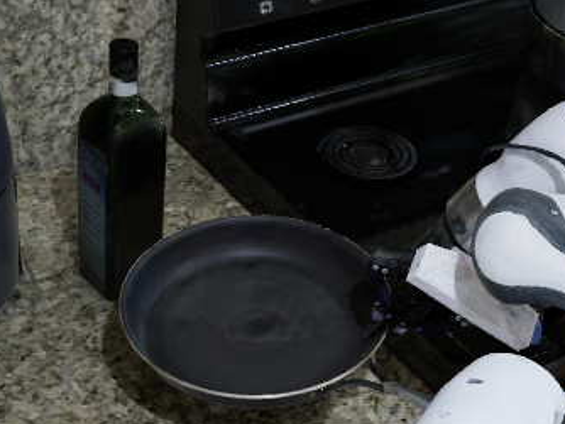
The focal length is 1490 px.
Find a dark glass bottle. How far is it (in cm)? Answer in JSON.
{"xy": [127, 196], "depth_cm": 160.0}
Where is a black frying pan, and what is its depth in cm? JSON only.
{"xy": [220, 326], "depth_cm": 154.8}
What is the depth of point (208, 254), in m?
1.62
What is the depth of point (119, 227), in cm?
161.4
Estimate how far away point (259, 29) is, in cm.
188.8
